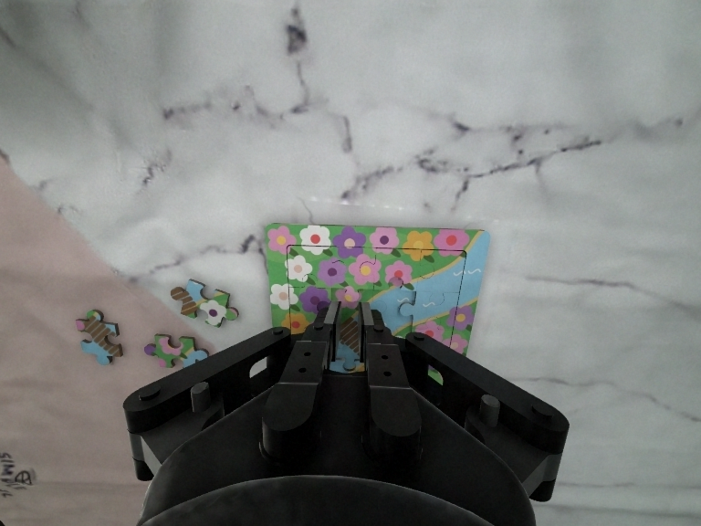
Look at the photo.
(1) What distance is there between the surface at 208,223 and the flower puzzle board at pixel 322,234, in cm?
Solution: About 7.8 centimetres
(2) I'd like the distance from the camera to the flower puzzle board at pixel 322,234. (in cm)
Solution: About 15.5 centimetres
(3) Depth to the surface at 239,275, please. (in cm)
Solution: About 17.2 centimetres
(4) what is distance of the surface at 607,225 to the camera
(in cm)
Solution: About 15.5 centimetres
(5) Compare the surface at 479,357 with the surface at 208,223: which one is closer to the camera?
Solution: The surface at 208,223
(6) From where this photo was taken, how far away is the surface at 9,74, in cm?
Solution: About 13.7 centimetres
